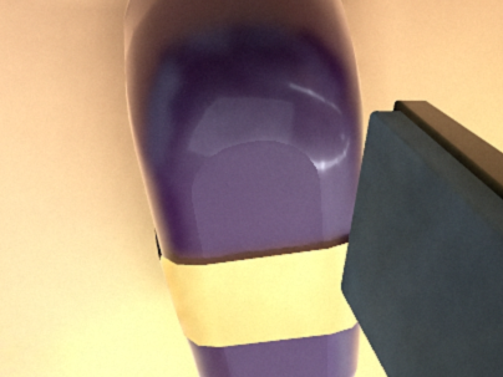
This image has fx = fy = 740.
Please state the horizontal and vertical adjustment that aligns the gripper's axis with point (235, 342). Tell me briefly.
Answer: It's 2.1 centimeters to the right and 4.2 centimeters down.
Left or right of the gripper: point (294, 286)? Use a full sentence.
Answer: In the photo, point (294, 286) is found to the right of the gripper.
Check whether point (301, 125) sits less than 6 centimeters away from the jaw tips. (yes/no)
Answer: Yes.
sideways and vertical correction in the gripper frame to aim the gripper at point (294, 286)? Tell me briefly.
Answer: Shift 2.9 centimeters to the right and 2.7 centimeters down.
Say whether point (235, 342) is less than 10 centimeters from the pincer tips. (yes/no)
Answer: Yes.
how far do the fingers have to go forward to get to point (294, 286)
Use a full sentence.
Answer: Ignoring sideways offset, point (294, 286) is ahead of the fingertips along the approach axis by 2.5 centimeters.
